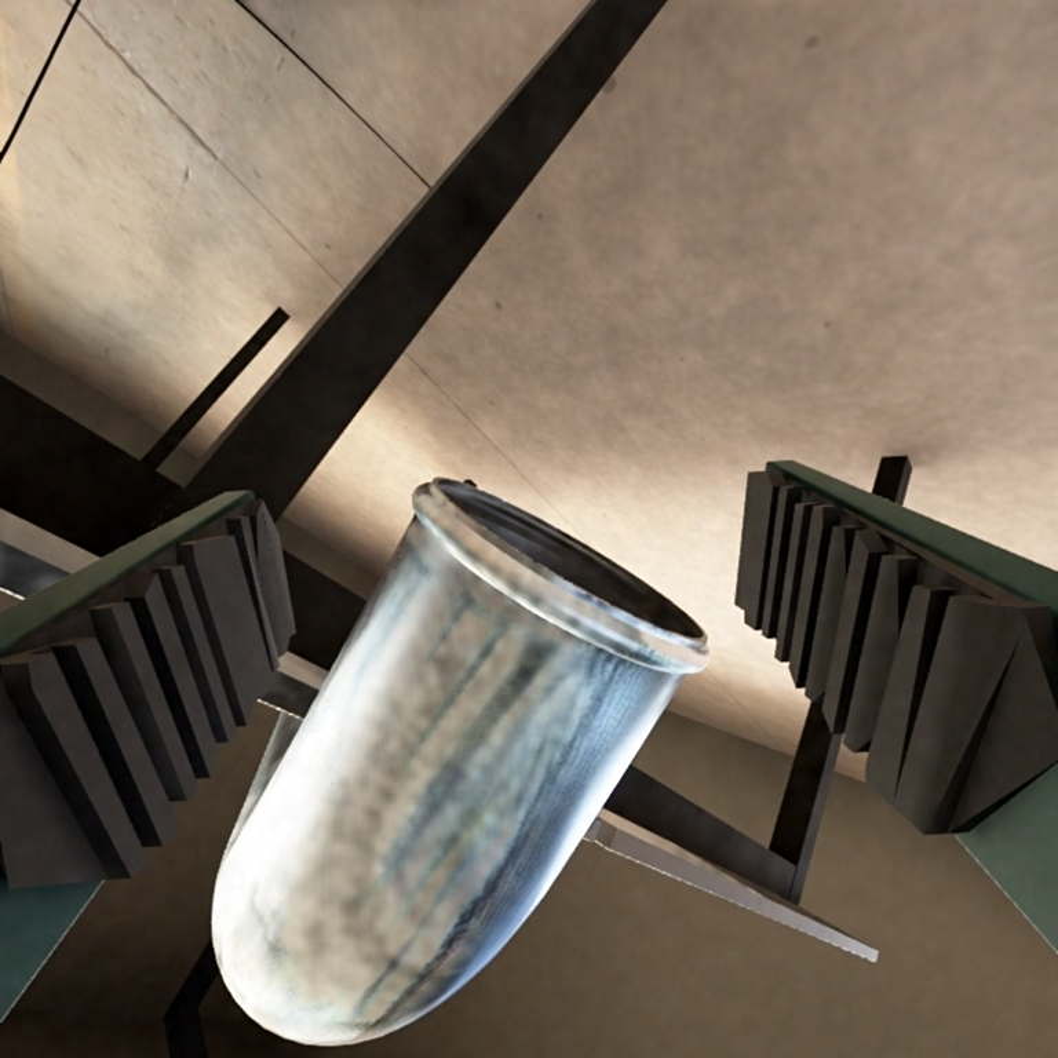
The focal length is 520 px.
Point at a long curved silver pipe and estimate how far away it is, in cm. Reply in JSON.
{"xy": [502, 667], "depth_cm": 12.3}
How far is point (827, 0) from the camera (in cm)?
62.5
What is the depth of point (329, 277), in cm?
160.2
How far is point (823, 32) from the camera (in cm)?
64.9
